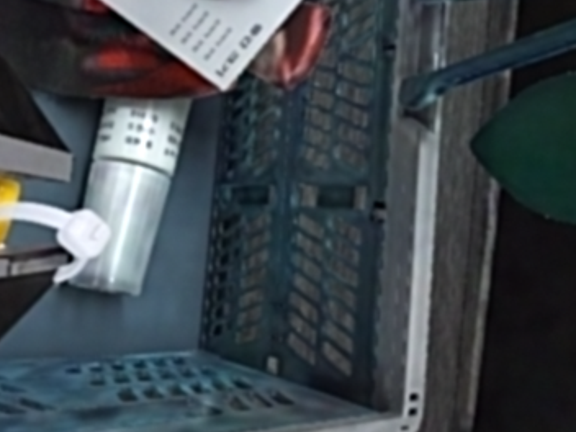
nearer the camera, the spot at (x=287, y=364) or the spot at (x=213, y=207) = spot at (x=287, y=364)
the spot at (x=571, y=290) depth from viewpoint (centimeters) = 44
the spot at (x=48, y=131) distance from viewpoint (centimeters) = 16
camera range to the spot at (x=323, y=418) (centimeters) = 26
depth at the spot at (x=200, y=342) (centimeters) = 38
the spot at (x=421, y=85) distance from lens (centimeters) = 27
